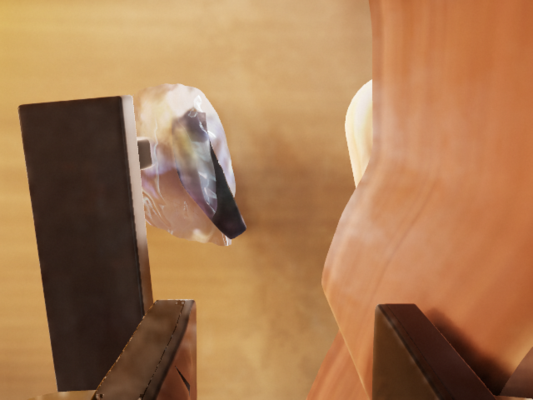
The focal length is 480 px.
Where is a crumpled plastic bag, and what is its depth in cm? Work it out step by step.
Pixel: (196, 162)
Endpoints: (164, 84), (200, 242)
Span in the image = √((200 − 164)² + (242 − 84)²) = 162 px
Real span ≈ 14.4 cm
Depth = focal length × real span / span in the image = 480 × 14.4 / 162 = 42.7 cm
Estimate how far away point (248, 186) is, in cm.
46.3
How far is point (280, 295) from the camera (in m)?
0.486
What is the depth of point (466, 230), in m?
0.089
